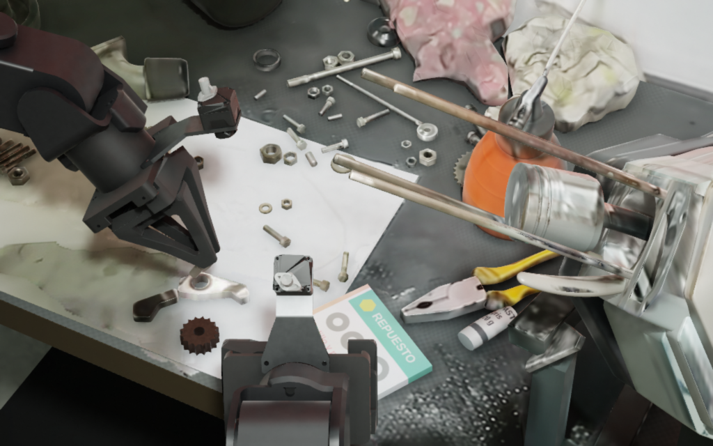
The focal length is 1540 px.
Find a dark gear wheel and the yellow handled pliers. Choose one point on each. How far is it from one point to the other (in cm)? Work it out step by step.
Dark gear wheel: pixel (202, 334), depth ≈ 125.9 cm
Yellow handled pliers: pixel (437, 305), depth ≈ 126.2 cm
Difference across the image ≈ 19.4 cm
Depth difference = 126.2 - 125.9 = 0.3 cm
Distance = sqrt(difference across the image^2 + depth difference^2) = sqrt(19.4^2 + 0.3^2) = 19.4 cm
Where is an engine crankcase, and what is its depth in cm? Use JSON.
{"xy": [657, 312], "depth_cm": 86.7}
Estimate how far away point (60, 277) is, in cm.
130.7
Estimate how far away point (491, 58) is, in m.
1.44
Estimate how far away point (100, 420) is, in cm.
193.3
